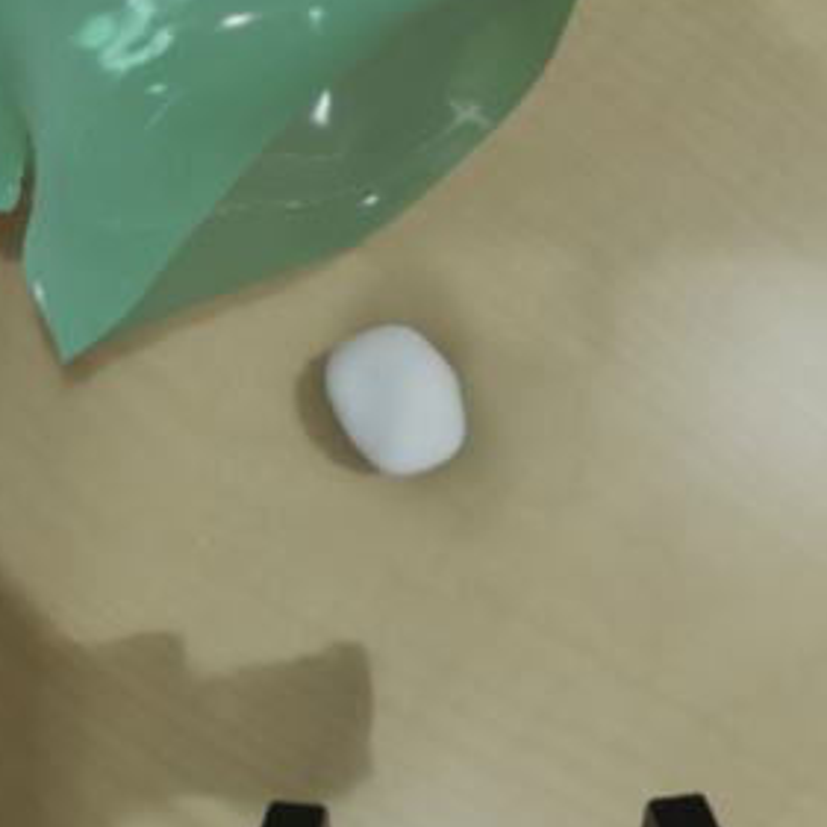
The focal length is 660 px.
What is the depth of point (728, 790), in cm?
15.1
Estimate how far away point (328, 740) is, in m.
0.154
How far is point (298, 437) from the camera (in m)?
0.159
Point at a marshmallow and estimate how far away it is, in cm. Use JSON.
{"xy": [419, 413], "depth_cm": 13.3}
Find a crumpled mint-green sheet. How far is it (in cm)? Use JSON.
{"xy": [225, 107], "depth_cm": 8.3}
